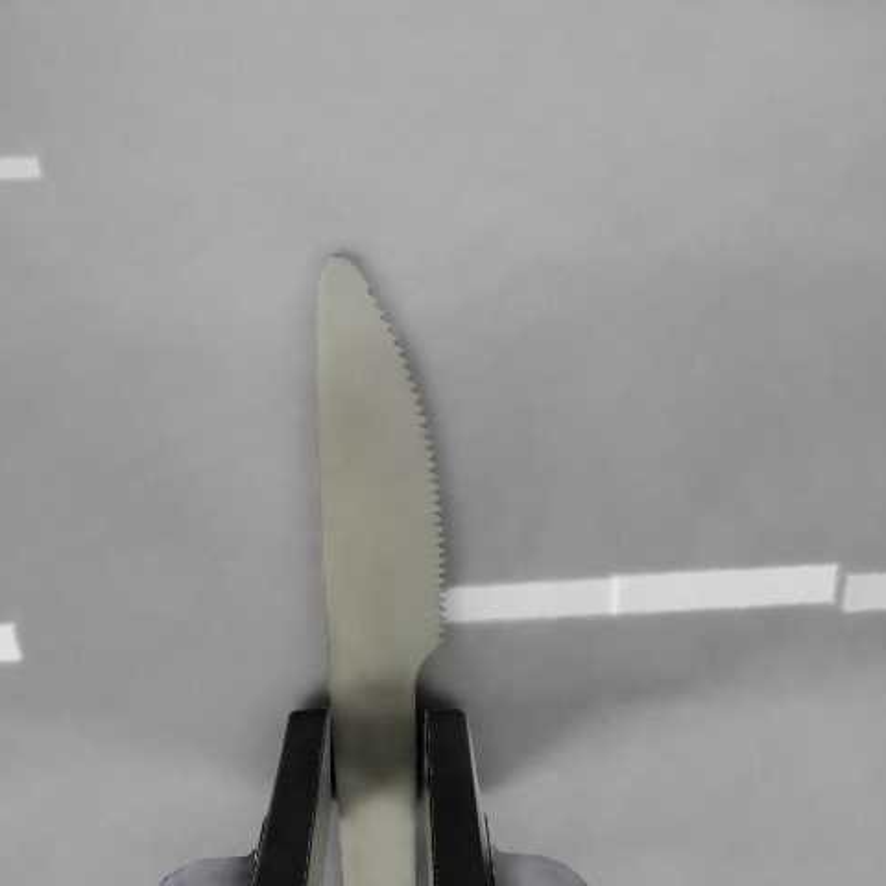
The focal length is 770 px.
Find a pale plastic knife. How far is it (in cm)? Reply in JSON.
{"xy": [359, 517], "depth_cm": 11.2}
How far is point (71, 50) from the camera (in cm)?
9.4
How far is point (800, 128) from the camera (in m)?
0.097
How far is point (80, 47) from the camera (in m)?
0.094
